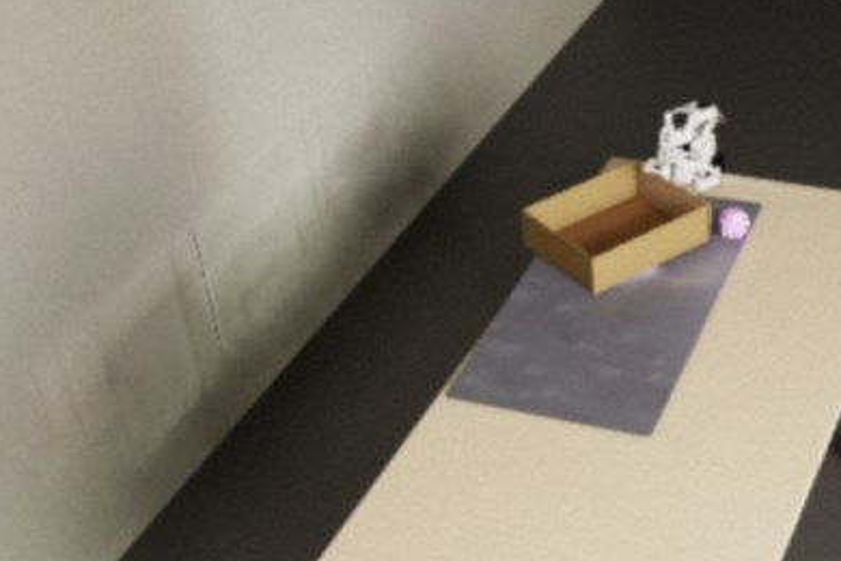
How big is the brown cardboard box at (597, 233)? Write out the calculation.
Real size ≈ 33.7 cm
Endpoints: (543, 258), (689, 192)
Apparent size = √((689 - 543)² + (258 - 192)²) = 160 px
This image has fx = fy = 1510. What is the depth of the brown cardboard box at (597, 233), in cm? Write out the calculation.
Depth = focal length × real size / apparent size = 1510 × 33.7 / 160 = 318.0 cm
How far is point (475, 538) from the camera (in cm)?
249.6
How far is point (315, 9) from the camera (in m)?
3.948
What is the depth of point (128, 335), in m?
3.466
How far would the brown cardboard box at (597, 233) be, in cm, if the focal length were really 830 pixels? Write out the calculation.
Depth = focal length × real size / apparent size = 830 × 33.7 / 160 = 174.8 cm
